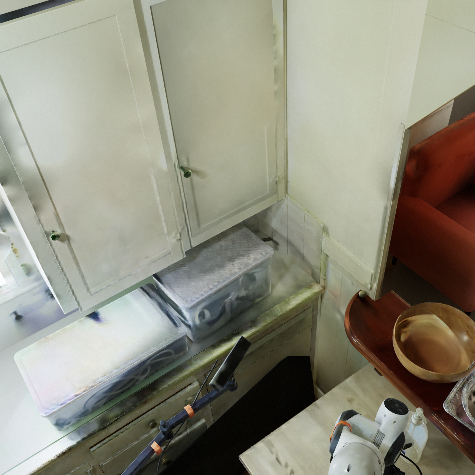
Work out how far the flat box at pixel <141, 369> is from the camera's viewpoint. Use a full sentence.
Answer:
The camera sees the flat box at pixel <141, 369> at a depth of 1.97 m.
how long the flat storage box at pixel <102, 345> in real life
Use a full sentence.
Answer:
Measured along its longest side, the flat storage box at pixel <102, 345> is about 0.57 m.
